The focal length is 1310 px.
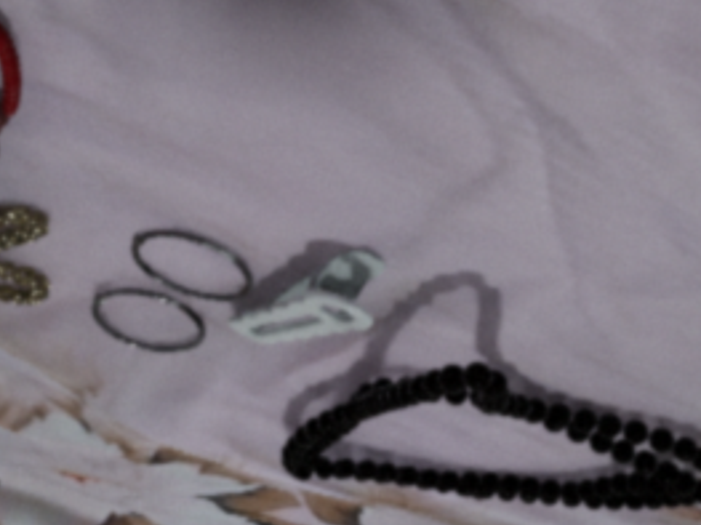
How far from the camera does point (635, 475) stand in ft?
1.156

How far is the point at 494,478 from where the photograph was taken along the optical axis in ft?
1.265

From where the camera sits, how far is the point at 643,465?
0.331 meters

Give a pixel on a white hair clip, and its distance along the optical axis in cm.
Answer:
(353, 267), 29.4 cm

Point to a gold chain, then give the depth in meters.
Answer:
(35, 294), 0.346 meters

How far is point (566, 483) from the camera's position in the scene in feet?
1.222

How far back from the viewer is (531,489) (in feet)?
1.241

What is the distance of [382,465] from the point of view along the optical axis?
0.397 metres

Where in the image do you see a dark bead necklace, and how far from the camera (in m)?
(673,483), 0.334 m
